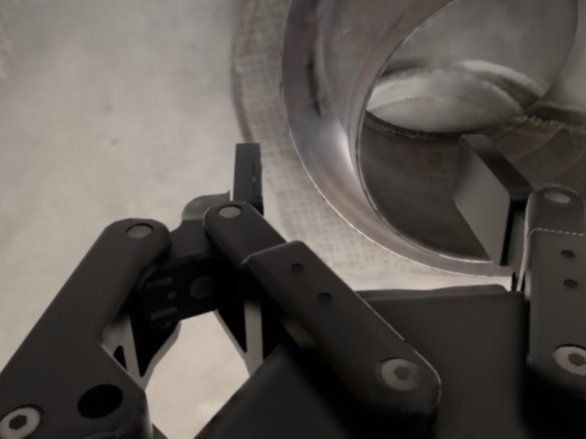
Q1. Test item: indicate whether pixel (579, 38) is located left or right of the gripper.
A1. right

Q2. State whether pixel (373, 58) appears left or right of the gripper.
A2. right

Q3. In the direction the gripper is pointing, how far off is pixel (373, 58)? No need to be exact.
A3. roughly 4 cm

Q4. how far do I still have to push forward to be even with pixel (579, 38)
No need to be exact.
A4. roughly 12 cm

